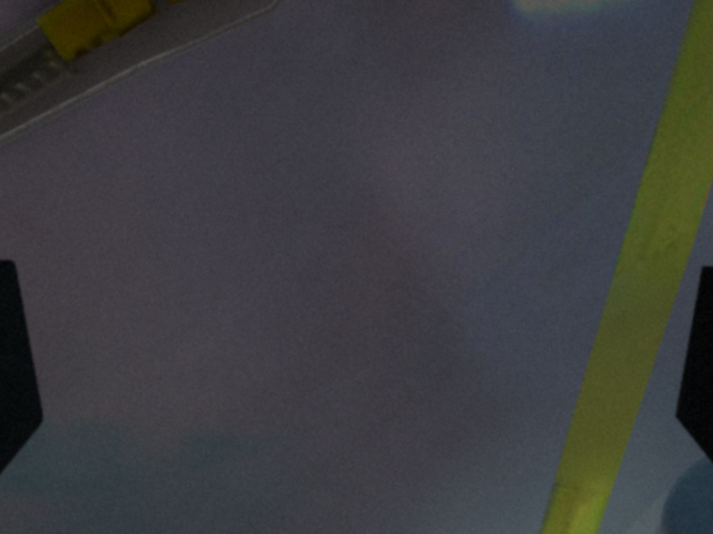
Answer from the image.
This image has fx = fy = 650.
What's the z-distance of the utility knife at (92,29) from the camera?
The camera is 14.5 cm from the utility knife at (92,29).
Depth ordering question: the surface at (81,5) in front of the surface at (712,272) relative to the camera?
no
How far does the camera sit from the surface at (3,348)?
Somewhere near 7.3 cm.
